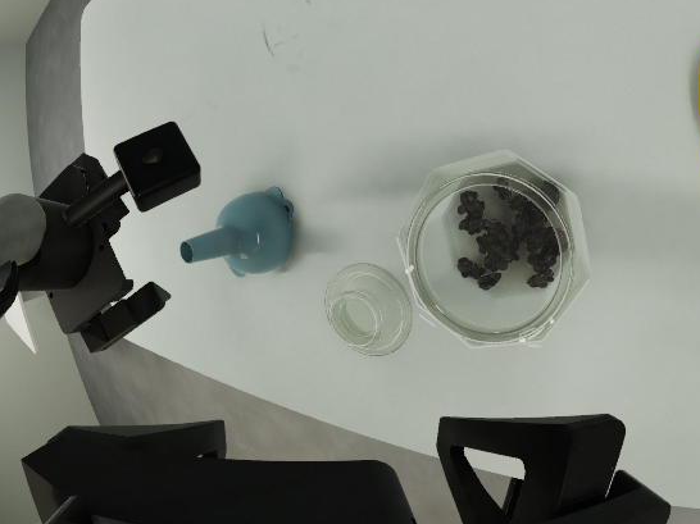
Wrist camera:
viewer distance to the blue funnel at [267, 244] (metres) ... 0.391
depth of the clear jar lid at [375, 308] (metres) ... 0.328
the blue funnel at [267, 244] ↔ the clear jar lid at [375, 308] distance (metres) ... 0.141
